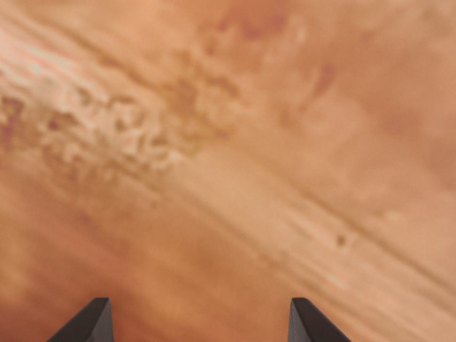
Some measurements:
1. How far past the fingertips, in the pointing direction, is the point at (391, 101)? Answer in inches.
0.9
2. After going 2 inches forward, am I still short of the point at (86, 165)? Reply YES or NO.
NO.
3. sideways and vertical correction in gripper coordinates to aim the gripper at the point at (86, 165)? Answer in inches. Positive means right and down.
[-0.9, -0.9]
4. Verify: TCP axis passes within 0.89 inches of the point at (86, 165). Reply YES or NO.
NO.
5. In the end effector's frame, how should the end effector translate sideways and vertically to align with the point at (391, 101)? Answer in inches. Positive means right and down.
[1.5, -1.4]
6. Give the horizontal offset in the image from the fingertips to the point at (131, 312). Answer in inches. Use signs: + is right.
-0.6
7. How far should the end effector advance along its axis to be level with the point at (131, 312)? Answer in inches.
0.5
